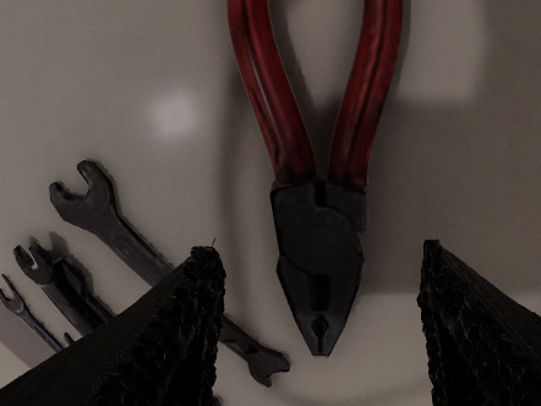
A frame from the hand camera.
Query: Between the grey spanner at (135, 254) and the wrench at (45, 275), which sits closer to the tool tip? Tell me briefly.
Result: The grey spanner is closer.
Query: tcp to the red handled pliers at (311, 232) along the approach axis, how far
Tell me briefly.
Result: Roughly 2.4 cm.
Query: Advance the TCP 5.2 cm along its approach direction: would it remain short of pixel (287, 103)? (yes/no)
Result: no
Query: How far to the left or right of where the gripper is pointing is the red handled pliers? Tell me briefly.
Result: It comes to 0.3 cm to the left.
